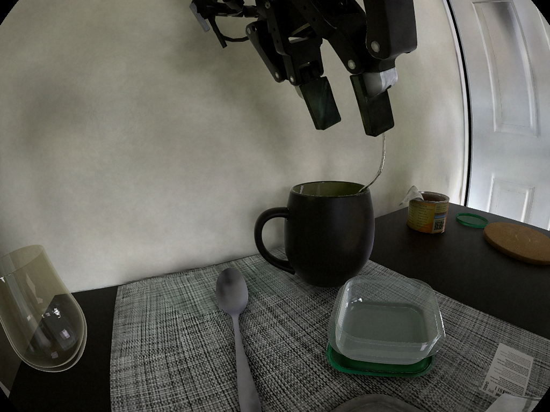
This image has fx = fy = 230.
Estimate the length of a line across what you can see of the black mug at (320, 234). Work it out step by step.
Real size ≈ 12.7 cm
Endpoints: (254, 234), (374, 234)
Size in pixels = 374 - 254 = 120 px
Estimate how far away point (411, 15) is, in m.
0.063
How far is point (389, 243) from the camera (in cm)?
33.6
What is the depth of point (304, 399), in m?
0.115
